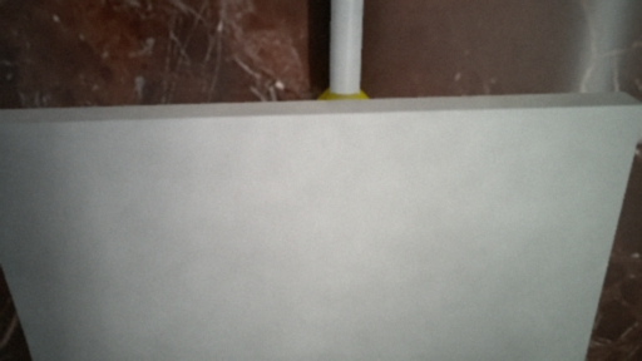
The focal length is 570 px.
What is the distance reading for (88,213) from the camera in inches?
2.64

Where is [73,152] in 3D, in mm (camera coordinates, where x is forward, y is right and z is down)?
(63, -28, -3)

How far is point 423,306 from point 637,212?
6.40 inches

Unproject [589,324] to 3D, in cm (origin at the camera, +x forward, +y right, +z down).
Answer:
(7.6, 3.6, 1.9)

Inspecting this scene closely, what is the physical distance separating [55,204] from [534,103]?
0.185ft

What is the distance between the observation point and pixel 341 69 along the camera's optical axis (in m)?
0.166

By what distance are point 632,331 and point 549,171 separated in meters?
0.197

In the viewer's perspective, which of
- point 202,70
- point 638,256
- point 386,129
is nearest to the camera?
point 386,129

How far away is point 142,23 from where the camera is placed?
0.578 ft

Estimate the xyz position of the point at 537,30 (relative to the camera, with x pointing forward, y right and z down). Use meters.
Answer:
(0.175, 0.067, -0.046)

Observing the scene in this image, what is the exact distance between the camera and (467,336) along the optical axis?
76mm

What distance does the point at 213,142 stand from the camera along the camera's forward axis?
0.063m

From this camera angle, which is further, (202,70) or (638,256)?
(638,256)

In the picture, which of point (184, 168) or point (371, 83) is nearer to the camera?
point (184, 168)

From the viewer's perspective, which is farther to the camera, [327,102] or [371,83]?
[371,83]

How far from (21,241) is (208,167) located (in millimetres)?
25

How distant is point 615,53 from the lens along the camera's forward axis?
178 millimetres

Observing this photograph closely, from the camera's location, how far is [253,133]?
0.206ft

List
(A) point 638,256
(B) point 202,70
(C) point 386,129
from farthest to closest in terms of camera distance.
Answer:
1. (A) point 638,256
2. (B) point 202,70
3. (C) point 386,129

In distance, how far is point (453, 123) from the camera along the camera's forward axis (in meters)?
0.063

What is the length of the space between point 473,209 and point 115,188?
4.2cm

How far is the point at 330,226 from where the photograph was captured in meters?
0.068

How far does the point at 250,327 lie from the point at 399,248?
0.89 inches
